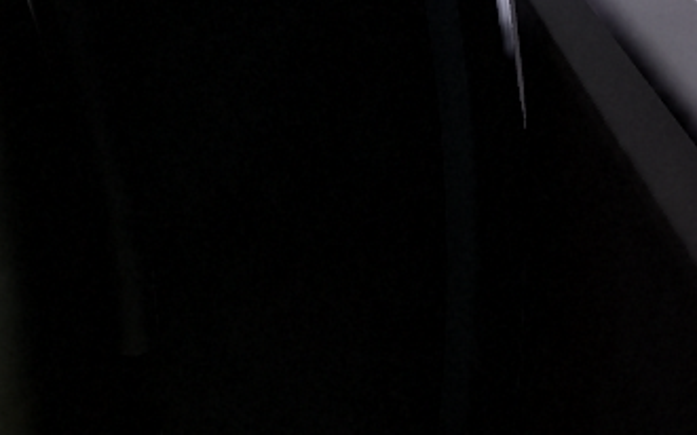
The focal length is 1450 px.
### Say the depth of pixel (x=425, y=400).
The range from the camera to pixel (x=425, y=400) is 8.1 cm.

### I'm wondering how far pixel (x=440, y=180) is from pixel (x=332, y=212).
In the real scene, pixel (x=332, y=212) and pixel (x=440, y=180) are separated by 0.6 cm, point to point.

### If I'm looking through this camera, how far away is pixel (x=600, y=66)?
The distance from the camera to pixel (x=600, y=66) is 6.5 cm.

